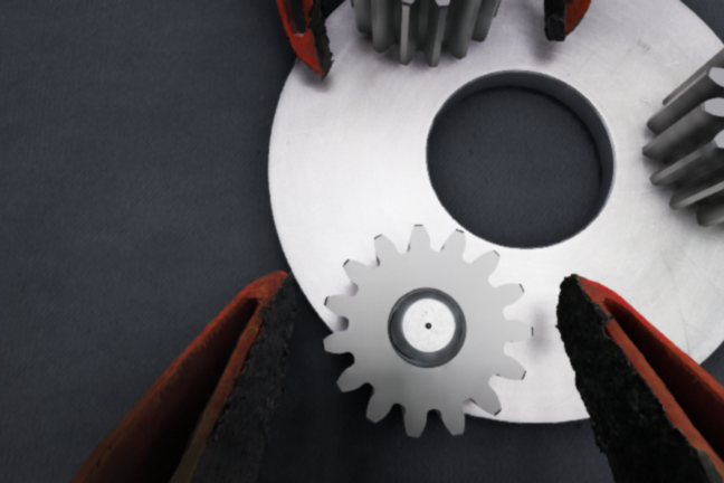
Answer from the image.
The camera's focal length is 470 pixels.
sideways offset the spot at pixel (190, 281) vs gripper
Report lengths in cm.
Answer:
6 left
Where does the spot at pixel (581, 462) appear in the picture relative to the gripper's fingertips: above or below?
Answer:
below
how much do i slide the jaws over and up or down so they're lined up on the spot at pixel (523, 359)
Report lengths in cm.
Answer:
3 right, then 2 down
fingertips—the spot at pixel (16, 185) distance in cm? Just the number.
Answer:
12
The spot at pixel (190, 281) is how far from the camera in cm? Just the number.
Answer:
13
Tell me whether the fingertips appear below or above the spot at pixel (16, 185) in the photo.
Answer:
below
